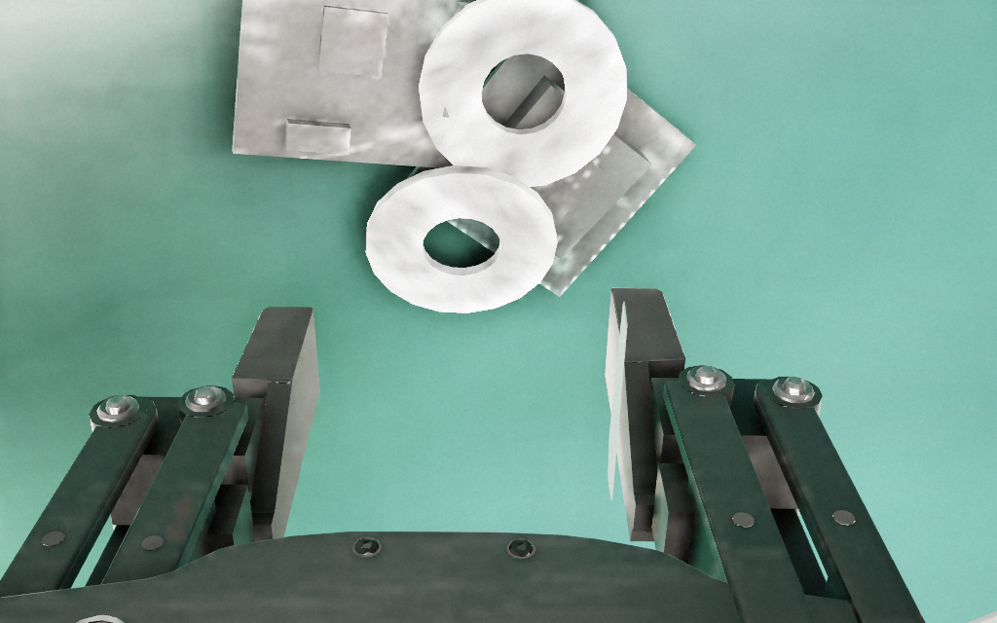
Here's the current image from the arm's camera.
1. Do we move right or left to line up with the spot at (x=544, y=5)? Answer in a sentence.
For the spot at (x=544, y=5), it's right.
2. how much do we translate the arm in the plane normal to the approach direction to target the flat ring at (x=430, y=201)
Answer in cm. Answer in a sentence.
Go 0.6 centimetres left and 0.9 centimetres up.
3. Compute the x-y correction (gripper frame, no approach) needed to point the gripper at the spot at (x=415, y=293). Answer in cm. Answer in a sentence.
The gripper should go 1.0 centimetres left and 1.2 centimetres down.
